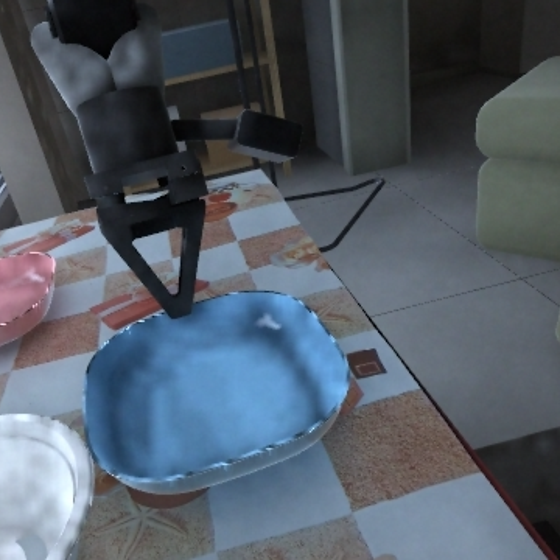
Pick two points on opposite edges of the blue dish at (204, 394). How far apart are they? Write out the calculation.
Real size ≈ 14.7 cm
Opposite edges: (84, 433), (340, 348)
Apparent size = √((340 - 84)² + (433 - 348)²) = 270 px
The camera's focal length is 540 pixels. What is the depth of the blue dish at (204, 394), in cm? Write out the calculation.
Distance from the camera = focal length × real size / apparent size = 540 × 14.7 / 270 = 29.4 cm
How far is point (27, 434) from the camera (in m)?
0.287
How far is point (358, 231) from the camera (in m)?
1.734
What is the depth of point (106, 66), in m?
0.329
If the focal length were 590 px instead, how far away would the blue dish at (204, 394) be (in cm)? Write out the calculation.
Distance from the camera = focal length × real size / apparent size = 590 × 14.7 / 270 = 32.1 cm
